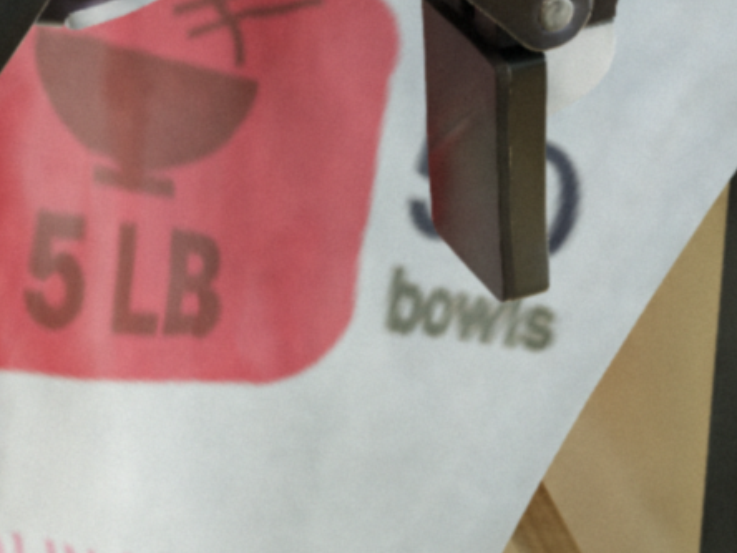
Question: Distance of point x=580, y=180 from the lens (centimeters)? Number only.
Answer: 90.0

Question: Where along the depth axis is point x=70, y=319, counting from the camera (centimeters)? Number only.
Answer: 88.0

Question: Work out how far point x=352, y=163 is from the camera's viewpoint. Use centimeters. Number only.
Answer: 89.3

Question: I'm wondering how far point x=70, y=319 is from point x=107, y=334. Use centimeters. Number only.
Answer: 0.6

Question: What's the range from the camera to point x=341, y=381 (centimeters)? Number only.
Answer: 89.9

